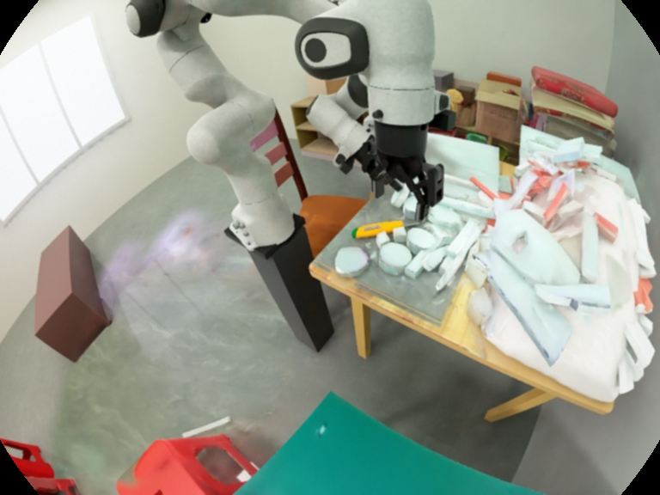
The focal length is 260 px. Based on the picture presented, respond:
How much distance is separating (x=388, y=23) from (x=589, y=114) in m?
1.08

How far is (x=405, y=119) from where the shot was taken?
281 millimetres

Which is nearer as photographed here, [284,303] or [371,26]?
[371,26]

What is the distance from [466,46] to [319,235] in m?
1.71

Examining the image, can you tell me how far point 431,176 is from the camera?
1.063 ft

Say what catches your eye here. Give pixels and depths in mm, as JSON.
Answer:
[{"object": "large open carton", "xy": [500, 119], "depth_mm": 1259}, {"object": "red quilt", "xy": [571, 88], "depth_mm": 580}, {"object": "white foam disc", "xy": [349, 263], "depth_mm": 630}]

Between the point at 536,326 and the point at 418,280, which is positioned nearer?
the point at 536,326

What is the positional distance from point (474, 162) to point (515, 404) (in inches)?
36.20

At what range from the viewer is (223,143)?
0.45 metres

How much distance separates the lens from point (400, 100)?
0.868 ft

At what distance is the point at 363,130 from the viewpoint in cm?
64.5

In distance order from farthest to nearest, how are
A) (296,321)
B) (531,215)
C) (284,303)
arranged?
(296,321)
(284,303)
(531,215)

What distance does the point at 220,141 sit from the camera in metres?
0.45

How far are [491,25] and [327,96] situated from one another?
1.60 metres

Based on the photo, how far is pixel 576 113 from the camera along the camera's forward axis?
2.045ft

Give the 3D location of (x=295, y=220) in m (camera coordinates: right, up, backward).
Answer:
(-0.103, 0.080, -0.771)

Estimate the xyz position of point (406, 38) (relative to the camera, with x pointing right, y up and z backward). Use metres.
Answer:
(0.081, 0.221, -0.208)

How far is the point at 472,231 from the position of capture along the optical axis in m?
0.61
